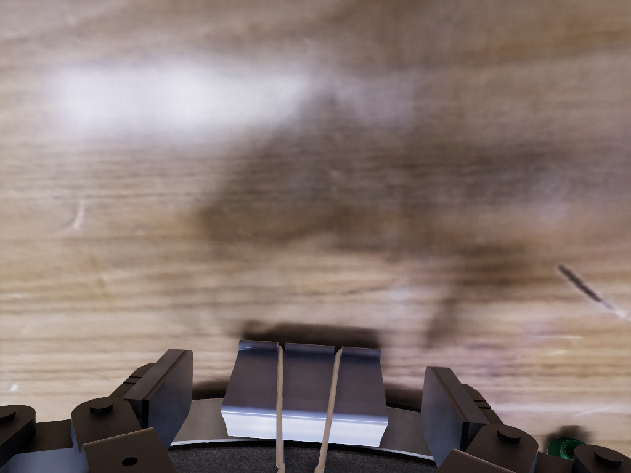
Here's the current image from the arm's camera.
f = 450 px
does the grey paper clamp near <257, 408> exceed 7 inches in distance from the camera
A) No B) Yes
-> A) No
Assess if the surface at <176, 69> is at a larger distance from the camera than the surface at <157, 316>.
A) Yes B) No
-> B) No
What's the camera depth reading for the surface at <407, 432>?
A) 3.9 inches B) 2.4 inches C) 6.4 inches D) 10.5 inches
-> C) 6.4 inches
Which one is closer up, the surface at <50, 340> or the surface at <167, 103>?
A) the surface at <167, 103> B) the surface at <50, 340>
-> A) the surface at <167, 103>
